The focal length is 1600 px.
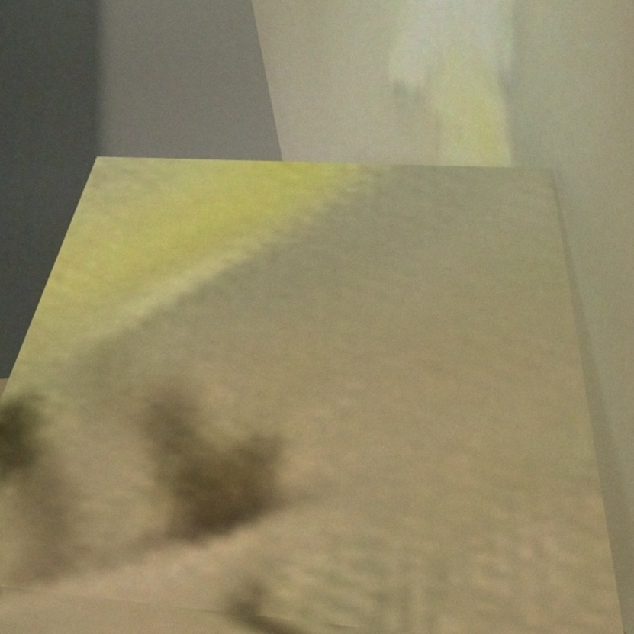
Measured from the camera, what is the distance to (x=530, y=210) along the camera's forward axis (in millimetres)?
453

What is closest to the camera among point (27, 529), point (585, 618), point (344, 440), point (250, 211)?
point (585, 618)

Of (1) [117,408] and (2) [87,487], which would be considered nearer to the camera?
(2) [87,487]

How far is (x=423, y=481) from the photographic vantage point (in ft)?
1.152

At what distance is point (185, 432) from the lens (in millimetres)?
367

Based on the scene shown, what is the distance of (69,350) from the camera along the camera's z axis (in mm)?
396

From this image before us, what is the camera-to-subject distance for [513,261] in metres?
0.429

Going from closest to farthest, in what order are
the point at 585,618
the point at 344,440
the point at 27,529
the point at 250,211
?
the point at 585,618 < the point at 27,529 < the point at 344,440 < the point at 250,211

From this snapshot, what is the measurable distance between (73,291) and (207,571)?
4.58 inches

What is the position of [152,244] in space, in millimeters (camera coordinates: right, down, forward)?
(-45, -20, 439)

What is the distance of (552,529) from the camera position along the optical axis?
0.337 meters

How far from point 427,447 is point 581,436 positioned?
0.117ft

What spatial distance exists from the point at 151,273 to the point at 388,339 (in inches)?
2.77

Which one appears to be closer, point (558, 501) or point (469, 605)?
point (469, 605)

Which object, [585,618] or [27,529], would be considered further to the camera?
[27,529]

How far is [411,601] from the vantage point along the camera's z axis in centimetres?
31.9

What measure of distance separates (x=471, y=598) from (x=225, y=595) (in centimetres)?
4.9

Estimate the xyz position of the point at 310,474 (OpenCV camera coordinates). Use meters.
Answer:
(-0.001, 0.035, 0.354)

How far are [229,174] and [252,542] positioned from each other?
165 millimetres

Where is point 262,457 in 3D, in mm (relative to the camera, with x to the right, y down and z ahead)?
(-12, 32, 359)

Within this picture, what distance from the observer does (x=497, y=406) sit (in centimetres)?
37.4

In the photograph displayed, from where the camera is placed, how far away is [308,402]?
37.6 centimetres

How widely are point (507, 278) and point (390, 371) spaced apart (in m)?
0.054
